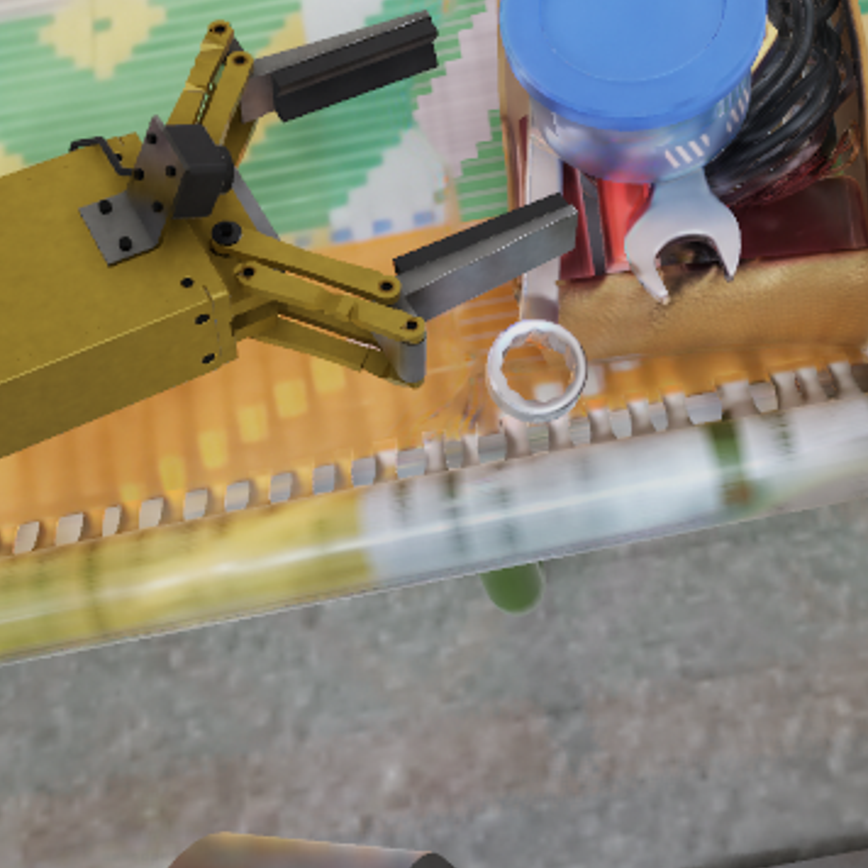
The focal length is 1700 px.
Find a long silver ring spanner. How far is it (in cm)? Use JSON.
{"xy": [542, 308], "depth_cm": 63.8}
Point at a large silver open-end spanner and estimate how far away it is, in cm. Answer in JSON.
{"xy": [681, 206], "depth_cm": 65.5}
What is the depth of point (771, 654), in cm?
111.2
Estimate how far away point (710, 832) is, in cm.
106.4
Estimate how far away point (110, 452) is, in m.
0.731
